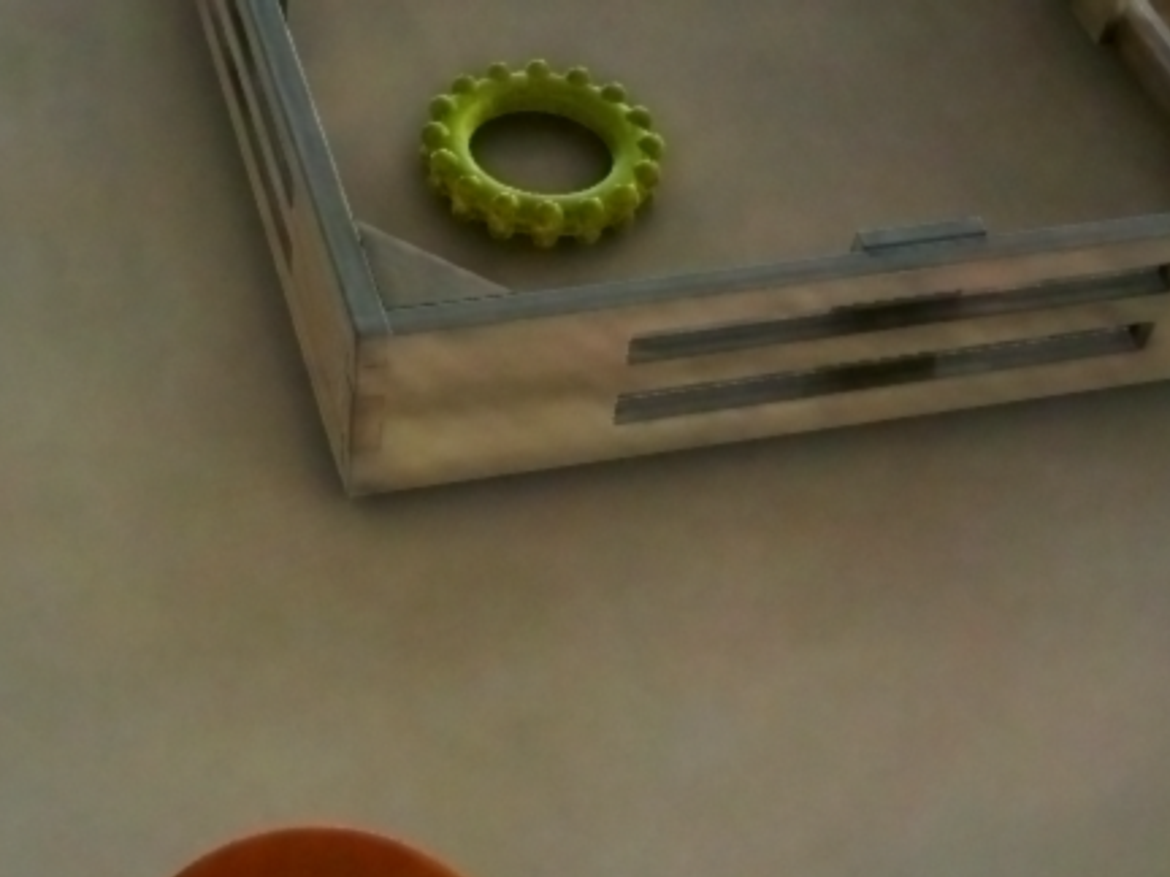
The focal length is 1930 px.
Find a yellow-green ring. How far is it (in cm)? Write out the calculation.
Location: (448, 174)
Opposite edges: (423, 130), (660, 175)
Span in the image = √((660 − 423)² + (175 − 130)²) = 241 px
Actual span ≈ 6.6 cm
Depth = focal length × actual span / span in the image = 1930 × 6.6 / 241 = 52.9 cm
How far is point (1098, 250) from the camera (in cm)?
46.4
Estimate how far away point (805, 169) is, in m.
0.549
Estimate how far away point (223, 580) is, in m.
0.452
